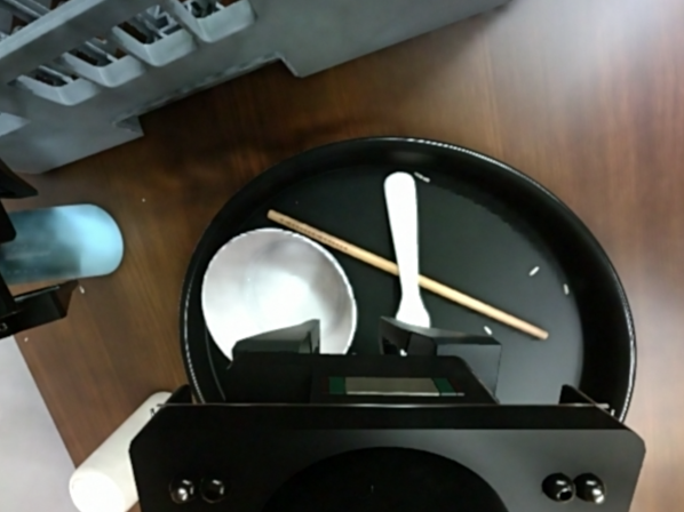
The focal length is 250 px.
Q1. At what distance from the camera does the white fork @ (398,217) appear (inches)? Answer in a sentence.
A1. Looking through the camera, the white fork @ (398,217) is about 7.5 inches away.

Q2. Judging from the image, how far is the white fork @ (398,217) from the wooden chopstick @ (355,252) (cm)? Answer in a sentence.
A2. The direct distance between the white fork @ (398,217) and the wooden chopstick @ (355,252) works out to 4.3 centimetres.

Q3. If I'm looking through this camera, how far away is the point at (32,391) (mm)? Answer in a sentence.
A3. From the lens, the point at (32,391) is about 310 millimetres away.

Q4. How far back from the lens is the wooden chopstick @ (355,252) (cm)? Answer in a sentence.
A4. The camera is separated from the wooden chopstick @ (355,252) by 20.1 centimetres.

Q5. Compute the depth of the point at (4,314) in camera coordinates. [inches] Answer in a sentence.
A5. The point at (4,314) has a depth from the camera of 5.1 inches.

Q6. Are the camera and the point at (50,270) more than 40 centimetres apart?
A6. no

